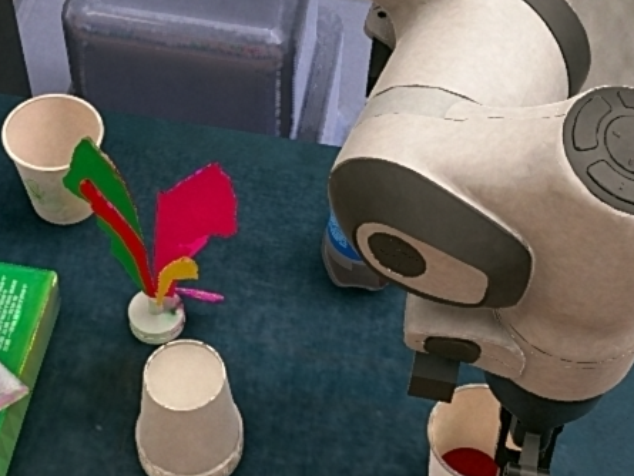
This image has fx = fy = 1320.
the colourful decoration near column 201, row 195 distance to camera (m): 0.895
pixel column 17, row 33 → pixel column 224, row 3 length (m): 0.260
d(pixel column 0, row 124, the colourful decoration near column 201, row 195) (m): 0.274
